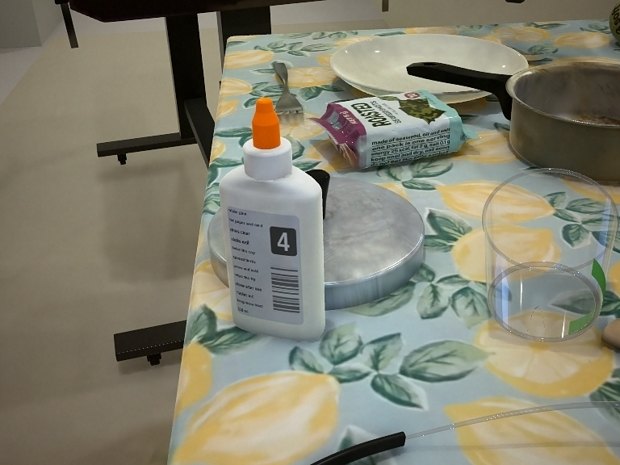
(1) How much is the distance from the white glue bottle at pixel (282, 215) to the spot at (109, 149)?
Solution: 2.081 metres
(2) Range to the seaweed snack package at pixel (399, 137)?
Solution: 0.625 metres
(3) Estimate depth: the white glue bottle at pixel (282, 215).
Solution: 0.390 metres
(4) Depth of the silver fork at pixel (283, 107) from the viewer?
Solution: 0.769 metres
